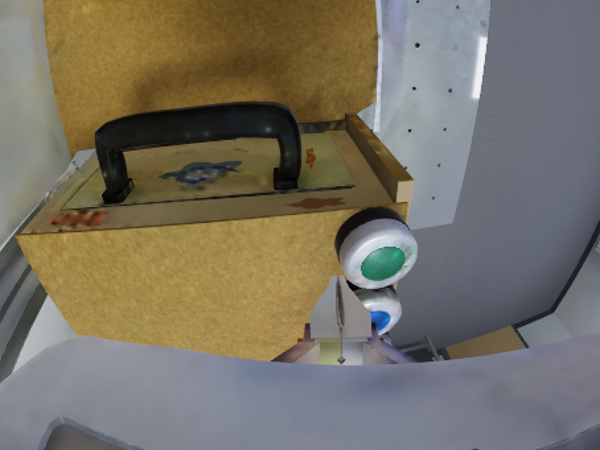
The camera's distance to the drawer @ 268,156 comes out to 379 millimetres.
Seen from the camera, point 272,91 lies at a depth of 414 millimetres.
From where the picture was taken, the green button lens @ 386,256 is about 257 millimetres away.
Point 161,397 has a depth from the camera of 71 millimetres.
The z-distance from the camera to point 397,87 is 613 millimetres.
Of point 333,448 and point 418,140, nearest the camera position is point 333,448.
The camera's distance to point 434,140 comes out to 696 millimetres.
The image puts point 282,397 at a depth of 74 millimetres.
